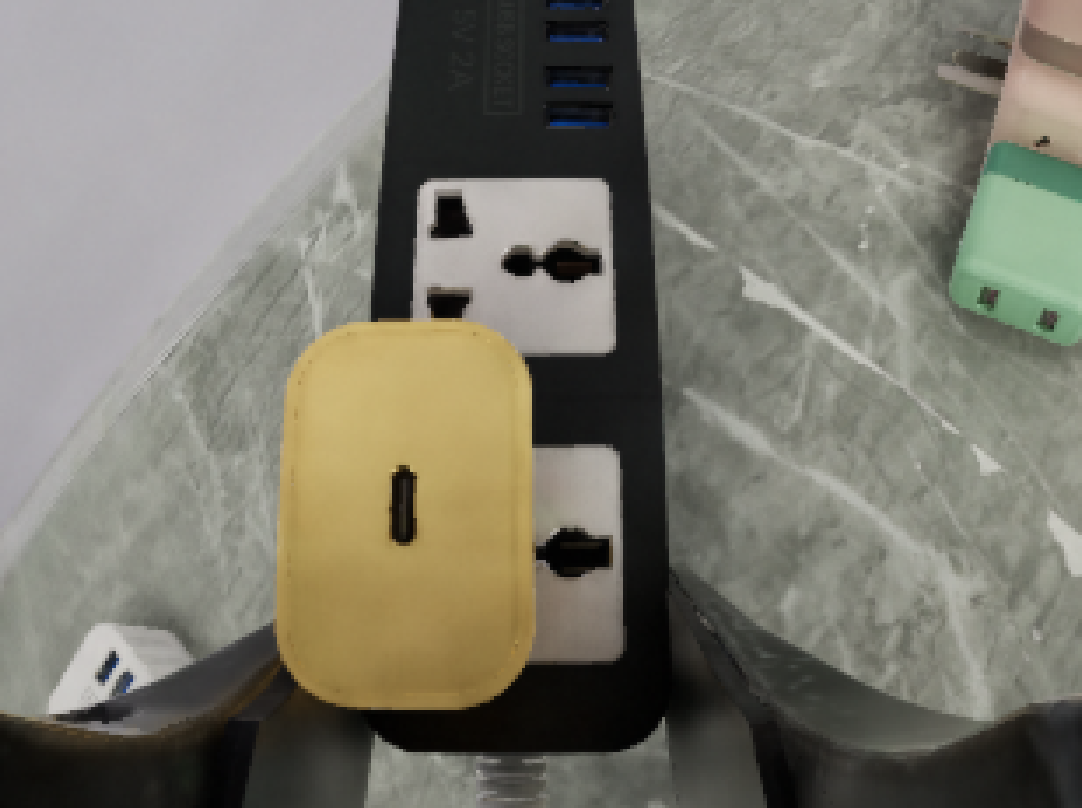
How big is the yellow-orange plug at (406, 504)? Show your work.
Actual size ≈ 4.2 cm
Opposite edges: (406, 322), (406, 709)
Apparent size = 709 - 322 = 387 px
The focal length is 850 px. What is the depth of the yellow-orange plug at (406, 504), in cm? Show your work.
Distance = focal length * actual size / apparent size = 850 * 4.2 / 387 = 9.2 cm
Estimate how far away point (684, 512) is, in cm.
23.9
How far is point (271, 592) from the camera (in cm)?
27.2
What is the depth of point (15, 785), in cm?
4.3
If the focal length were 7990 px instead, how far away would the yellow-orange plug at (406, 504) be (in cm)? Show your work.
Distance = focal length * actual size / apparent size = 7990 * 4.2 / 387 = 86.7 cm
